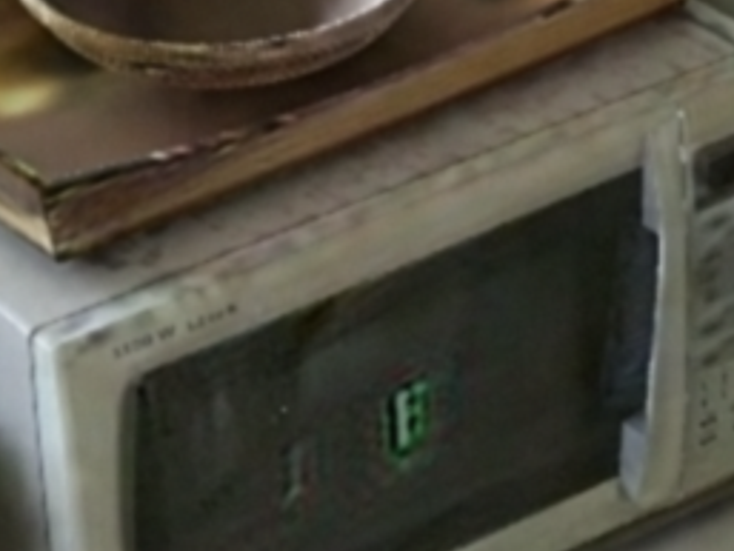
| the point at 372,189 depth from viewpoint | 2.32 m |
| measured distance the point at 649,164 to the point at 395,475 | 0.23 m |
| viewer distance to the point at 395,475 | 2.37 m |
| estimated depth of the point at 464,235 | 2.33 m |
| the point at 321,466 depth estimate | 2.33 m |
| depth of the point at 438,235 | 2.32 m |
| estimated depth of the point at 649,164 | 2.39 m |
